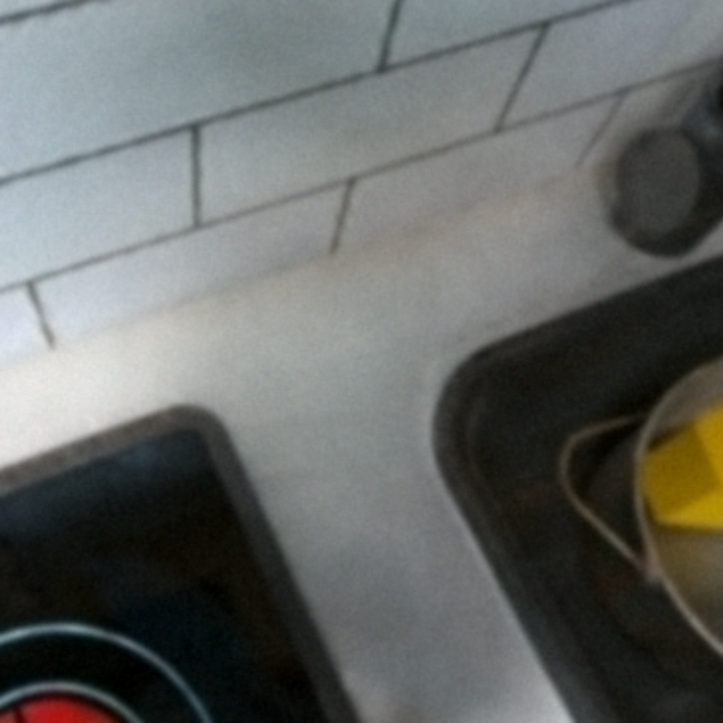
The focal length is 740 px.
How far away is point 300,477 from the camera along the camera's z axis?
224 millimetres

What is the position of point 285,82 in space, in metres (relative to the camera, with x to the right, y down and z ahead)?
(-0.020, -0.065, 0.189)

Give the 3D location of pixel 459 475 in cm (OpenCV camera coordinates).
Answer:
(2.8, 3.6, 22.9)

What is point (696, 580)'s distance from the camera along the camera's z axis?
30.0cm

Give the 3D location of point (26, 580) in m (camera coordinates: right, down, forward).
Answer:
(-0.093, 0.061, 0.188)

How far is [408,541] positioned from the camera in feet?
0.726

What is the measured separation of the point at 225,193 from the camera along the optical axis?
8.28 inches

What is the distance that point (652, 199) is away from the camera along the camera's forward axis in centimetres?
27.1

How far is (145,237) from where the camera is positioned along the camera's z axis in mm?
208

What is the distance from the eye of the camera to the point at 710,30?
26.8 cm

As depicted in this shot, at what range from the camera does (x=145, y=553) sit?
199 millimetres

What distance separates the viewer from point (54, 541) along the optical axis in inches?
7.67
